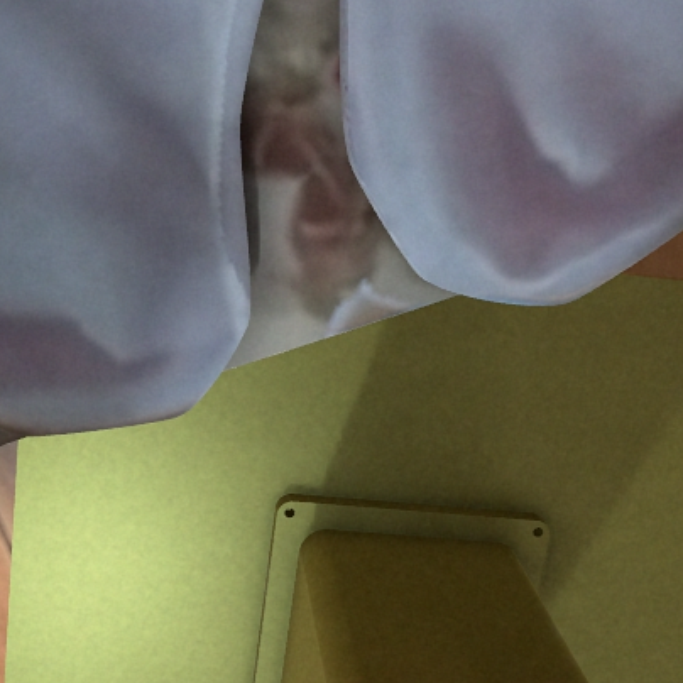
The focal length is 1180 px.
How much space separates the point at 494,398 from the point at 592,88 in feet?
1.719

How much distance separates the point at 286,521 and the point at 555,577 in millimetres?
187

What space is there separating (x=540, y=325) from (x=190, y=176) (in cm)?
52.9

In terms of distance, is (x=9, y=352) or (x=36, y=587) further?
(x=36, y=587)

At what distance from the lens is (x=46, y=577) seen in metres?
0.740

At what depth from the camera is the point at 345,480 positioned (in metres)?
0.746

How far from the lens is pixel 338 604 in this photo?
2.132 feet

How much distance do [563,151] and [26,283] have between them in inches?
4.22

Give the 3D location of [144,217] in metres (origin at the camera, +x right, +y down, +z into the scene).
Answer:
(-0.038, -0.024, 0.227)

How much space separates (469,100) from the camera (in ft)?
0.736

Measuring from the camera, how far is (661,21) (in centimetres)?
22.6

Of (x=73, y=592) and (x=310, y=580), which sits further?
(x=73, y=592)

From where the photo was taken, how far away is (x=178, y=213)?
22.7 cm

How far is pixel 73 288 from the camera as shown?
0.229 m

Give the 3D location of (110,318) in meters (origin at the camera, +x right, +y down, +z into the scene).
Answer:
(-0.045, -0.004, 0.231)

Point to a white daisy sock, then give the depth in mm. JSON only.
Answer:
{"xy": [100, 136], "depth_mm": 222}

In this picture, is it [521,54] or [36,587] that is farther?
[36,587]

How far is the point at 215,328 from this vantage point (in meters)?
0.234
